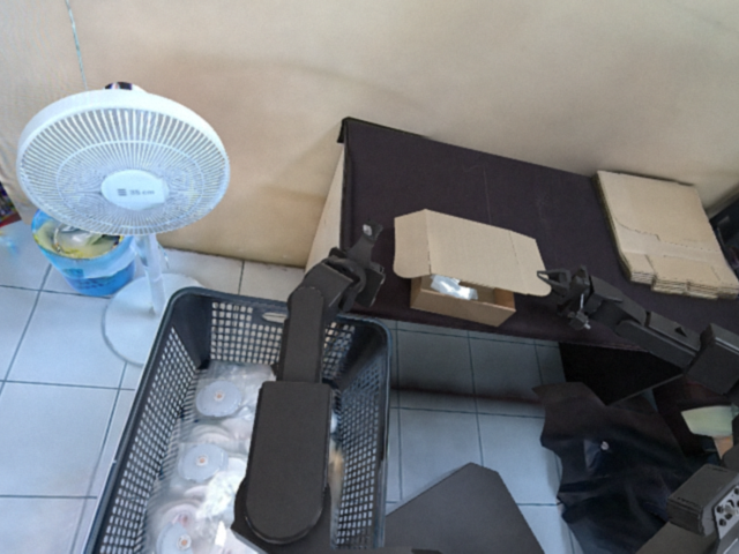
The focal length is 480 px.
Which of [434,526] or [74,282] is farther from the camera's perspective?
[74,282]

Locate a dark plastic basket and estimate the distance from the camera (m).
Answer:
(194, 322), 0.977 m

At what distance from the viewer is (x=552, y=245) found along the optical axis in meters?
1.22

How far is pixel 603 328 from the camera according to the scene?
112.0 centimetres

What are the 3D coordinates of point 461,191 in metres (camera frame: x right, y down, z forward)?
(0.237, -0.221, 1.227)

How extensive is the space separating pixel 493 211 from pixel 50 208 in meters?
0.97

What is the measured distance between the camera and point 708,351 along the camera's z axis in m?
0.91

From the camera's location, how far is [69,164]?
0.84 m

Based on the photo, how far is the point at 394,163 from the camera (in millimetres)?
1214

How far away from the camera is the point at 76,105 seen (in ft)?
2.57

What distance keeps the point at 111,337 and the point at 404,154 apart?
3.553 feet

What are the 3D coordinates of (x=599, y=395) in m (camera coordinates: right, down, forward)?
(0.839, 0.430, 1.724)

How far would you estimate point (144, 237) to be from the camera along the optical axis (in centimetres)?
121.1

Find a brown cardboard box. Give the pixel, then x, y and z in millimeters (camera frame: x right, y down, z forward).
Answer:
(445, 239), at (158, -78, 997)

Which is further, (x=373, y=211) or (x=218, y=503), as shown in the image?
(x=373, y=211)

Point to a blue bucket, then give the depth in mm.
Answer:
(84, 274), 1442 mm

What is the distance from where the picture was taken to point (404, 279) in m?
1.04

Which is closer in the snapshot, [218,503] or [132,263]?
[218,503]

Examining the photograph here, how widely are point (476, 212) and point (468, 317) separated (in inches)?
12.26

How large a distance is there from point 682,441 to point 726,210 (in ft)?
3.03
